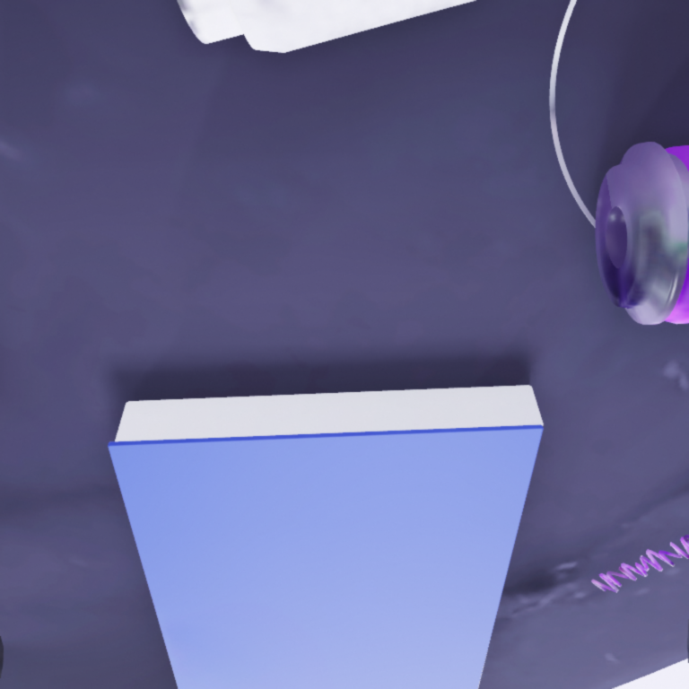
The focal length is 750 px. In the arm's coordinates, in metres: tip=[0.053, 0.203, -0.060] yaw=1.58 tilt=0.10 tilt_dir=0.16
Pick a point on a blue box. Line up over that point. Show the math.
Blue box: pixel (332, 579)
Where the gripper would land: (337, 494)
Gap right in the picture ≈ -0.002 m
Gap up in the picture ≈ -0.023 m
Picture right, in the arm's axes = (cos(yaw), sin(yaw)) = (cos(1.58), sin(1.58)) = (-0.009, 1.000)
Picture up, in the arm's axes = (-sin(yaw), cos(yaw)) = (-1.000, -0.009)
Move = gap right * picture right + gap up * picture up = -0.002 * (-0.009, 1.000) + (-0.023) * (-1.000, -0.009) = (0.023, -0.002) m
New position = tip + move = (0.053, 0.203) + (0.023, -0.002) = (0.076, 0.201) m
Distance to move = sqrt(0.023^2 + (-0.002)^2) = 0.023 m
Lined up to begin with (within 0.02 m)? 0.023 >= 0.02, so no
